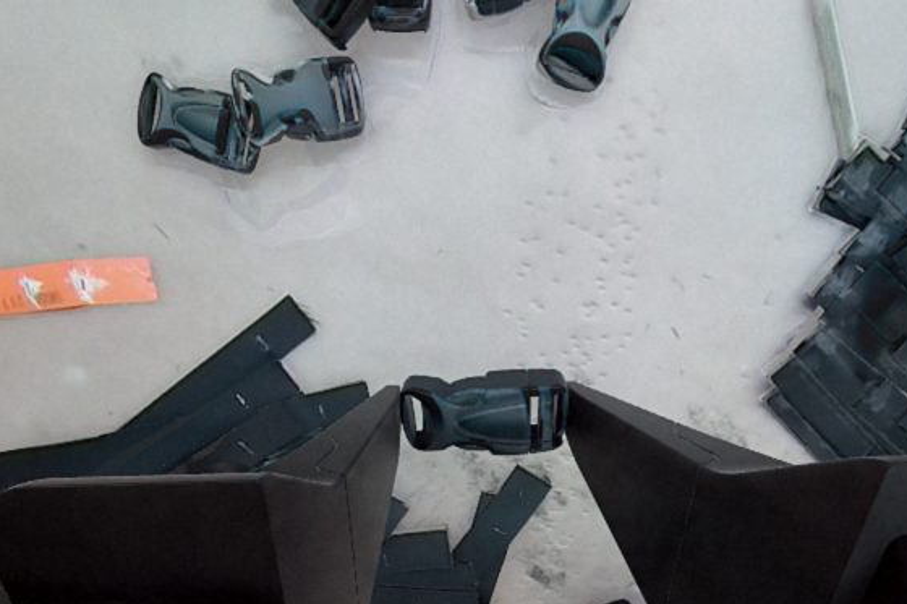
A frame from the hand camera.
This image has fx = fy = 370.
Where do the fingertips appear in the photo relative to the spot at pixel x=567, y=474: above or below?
Above.
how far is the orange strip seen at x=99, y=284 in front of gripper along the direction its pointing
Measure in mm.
Roughly 67 mm.
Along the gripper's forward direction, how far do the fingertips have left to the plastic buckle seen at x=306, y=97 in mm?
Roughly 63 mm.
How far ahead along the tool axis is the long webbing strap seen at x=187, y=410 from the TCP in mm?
Roughly 57 mm.
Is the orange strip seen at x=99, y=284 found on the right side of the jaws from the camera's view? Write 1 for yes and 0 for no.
0
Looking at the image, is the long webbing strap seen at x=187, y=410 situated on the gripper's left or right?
Left.
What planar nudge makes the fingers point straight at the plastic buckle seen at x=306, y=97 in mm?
59 mm to the left and 95 mm up.
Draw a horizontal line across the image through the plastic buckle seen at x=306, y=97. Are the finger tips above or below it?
Below.
